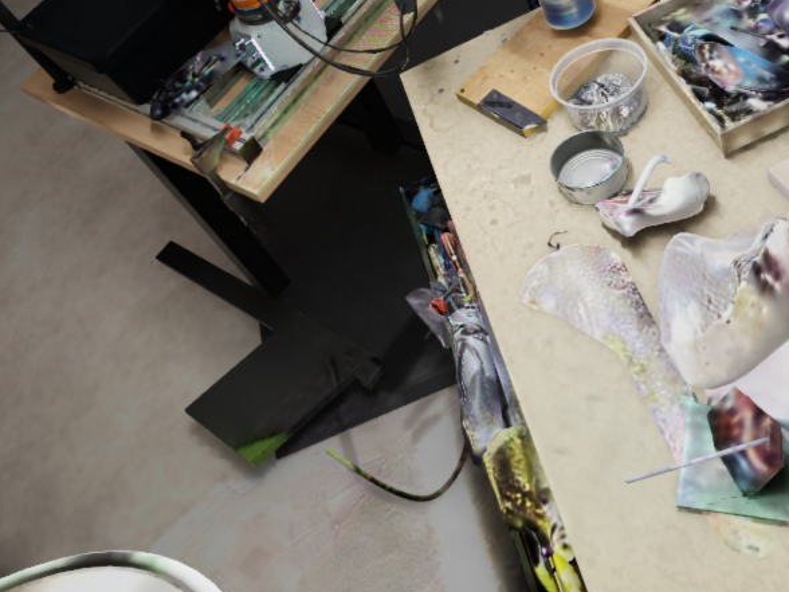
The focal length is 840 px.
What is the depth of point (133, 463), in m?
2.185
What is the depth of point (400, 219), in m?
2.344
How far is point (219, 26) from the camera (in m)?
1.759
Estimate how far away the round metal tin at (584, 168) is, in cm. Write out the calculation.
Actual size ≈ 8.9 cm
Edges: (556, 183), (623, 149)
Apparent size = √((623 - 556)² + (183 - 149)²) = 75 px
Distance = focal length · actual size / apparent size = 840 · 8.9 / 75 = 99.7 cm
